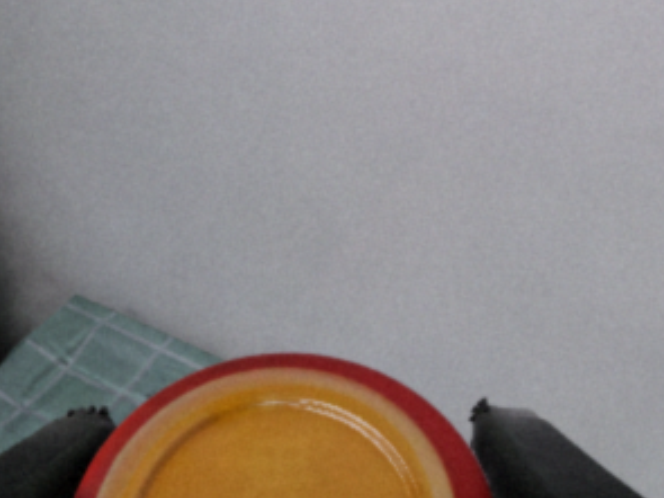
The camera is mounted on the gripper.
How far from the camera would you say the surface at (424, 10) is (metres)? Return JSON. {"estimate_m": 0.400}
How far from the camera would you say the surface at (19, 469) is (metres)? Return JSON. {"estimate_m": 0.073}
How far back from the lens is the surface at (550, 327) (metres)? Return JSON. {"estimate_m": 0.471}
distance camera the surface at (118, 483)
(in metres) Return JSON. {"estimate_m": 0.072}
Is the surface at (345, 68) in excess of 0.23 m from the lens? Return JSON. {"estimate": true}
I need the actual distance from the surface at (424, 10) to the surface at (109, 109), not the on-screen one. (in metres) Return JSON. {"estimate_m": 0.211}
